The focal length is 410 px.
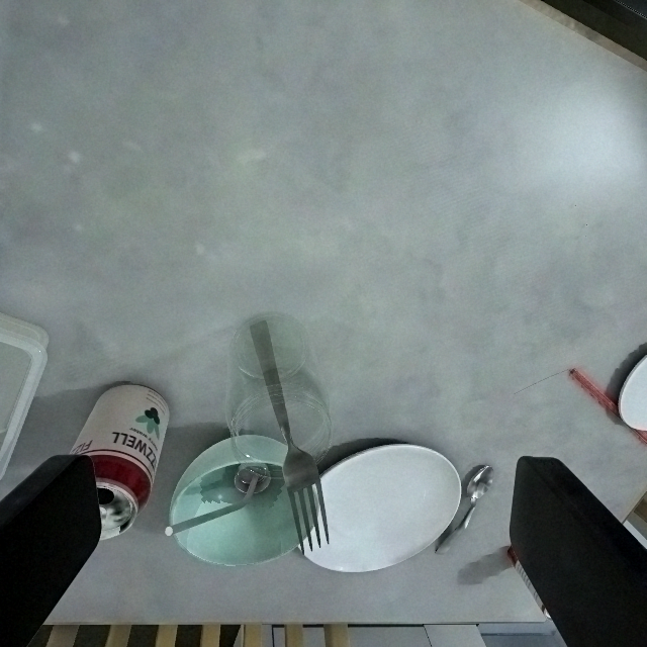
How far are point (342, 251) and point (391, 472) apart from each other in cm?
27.6

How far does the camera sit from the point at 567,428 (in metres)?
0.52

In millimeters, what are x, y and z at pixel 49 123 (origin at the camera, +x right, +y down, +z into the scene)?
(-192, -140, 290)

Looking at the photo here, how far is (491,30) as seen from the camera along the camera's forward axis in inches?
12.42

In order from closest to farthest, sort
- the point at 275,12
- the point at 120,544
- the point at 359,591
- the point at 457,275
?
the point at 275,12
the point at 457,275
the point at 120,544
the point at 359,591

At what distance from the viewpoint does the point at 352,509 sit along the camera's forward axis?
50.0 cm

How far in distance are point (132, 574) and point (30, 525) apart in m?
0.53

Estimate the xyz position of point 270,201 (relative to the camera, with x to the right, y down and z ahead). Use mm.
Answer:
(-43, -100, 338)

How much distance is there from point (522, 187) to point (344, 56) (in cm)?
19.2

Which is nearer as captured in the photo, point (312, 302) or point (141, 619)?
point (312, 302)

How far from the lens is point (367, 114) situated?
12.77 inches

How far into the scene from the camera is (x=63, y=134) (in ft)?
0.96

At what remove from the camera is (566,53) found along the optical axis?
0.33m

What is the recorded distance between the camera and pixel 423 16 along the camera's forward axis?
0.30 meters

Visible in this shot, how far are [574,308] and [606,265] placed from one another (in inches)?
2.05

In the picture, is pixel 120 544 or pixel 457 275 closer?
pixel 457 275

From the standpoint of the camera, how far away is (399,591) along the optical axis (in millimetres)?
595
